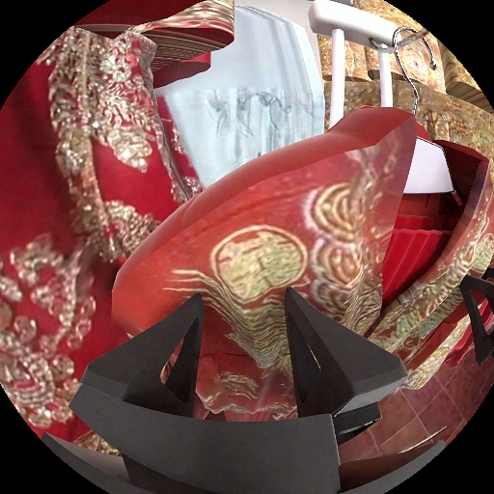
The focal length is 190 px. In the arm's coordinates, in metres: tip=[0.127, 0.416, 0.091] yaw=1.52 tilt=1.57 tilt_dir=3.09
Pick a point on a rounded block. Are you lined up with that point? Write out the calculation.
Rounded block: at (338, 50)
Going straight down, the gripper lands at: (245, 339)
Offset right in the picture ≈ 0.082 m
Offset up in the picture ≈ 0.071 m
Picture right, in the arm's axes = (cos(yaw), sin(yaw)) = (cos(1.52), sin(1.52)) = (0.051, 0.999)
Picture up, in the arm's axes = (-sin(yaw), cos(yaw)) = (-0.999, 0.051)
Move = offset right × picture right + offset up × picture up = 0.082 × (0.051, 0.999) + 0.071 × (-0.999, 0.051) = (-0.067, 0.086) m
Target = tip + move = (0.127, 0.416) + (-0.067, 0.086) = (0.060, 0.502) m
Length of the move = √((-0.067)² + 0.086²) = 0.109 m
Lined up (within 0.02 m)? 0.109 ≥ 0.02, so no
